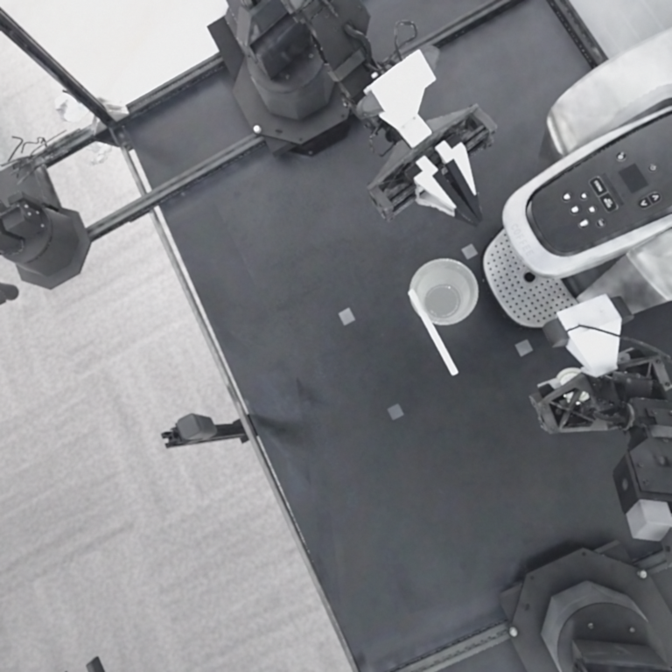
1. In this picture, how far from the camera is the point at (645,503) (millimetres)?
463
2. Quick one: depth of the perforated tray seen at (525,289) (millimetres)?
815
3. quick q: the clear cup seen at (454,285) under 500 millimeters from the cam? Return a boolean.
False
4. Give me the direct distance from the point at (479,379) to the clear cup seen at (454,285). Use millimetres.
148
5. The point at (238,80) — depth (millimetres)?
929
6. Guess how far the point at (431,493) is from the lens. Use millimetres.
830
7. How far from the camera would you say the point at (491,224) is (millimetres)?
869
